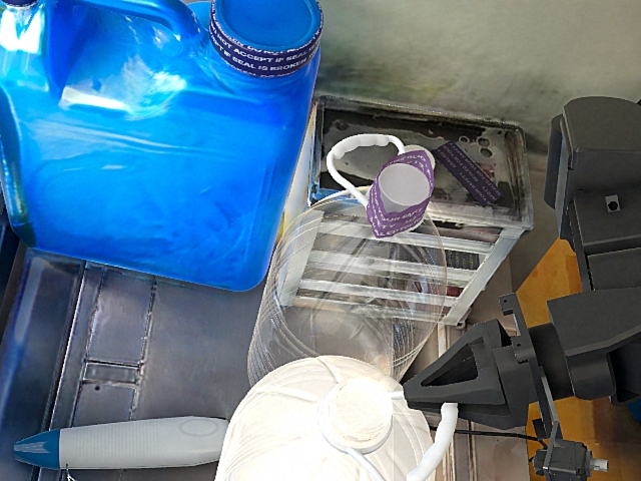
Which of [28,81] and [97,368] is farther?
[97,368]

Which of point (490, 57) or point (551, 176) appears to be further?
point (490, 57)

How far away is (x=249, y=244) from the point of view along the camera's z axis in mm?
1007

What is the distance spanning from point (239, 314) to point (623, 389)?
1.971ft

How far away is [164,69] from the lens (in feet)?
2.88

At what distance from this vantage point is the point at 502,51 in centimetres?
97.0

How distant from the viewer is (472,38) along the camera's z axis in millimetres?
958

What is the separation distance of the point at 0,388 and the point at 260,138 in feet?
1.51

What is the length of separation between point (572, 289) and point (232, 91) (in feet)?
4.78

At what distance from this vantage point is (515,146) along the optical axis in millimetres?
1049

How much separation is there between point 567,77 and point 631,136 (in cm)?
23.8

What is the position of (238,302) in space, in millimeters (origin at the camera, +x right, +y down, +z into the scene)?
(-111, 84, 1135)

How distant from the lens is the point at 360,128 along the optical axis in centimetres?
101.8

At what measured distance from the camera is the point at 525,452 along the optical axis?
1095 mm

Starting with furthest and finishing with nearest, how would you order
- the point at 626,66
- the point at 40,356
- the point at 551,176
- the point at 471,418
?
1. the point at 40,356
2. the point at 626,66
3. the point at 551,176
4. the point at 471,418

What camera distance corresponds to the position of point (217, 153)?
2.860 feet

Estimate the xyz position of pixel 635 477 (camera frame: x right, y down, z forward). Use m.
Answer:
(0.694, 0.522, 1.841)

